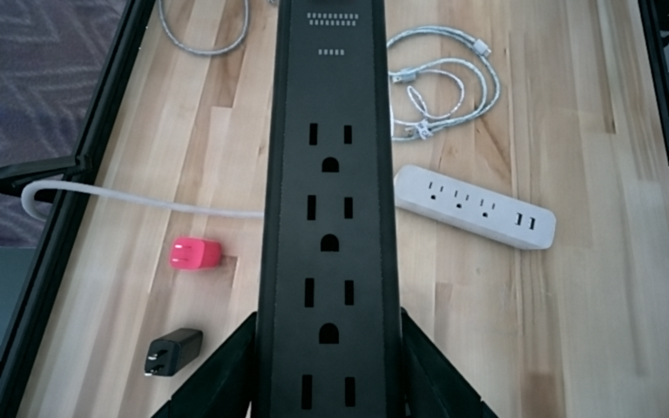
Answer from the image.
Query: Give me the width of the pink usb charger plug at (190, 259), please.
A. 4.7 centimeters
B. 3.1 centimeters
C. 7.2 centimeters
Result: B.
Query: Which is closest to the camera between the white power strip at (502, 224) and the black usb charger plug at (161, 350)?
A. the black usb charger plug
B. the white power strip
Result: A.
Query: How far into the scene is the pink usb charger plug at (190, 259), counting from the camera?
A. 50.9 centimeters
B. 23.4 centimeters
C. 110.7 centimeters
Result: B.
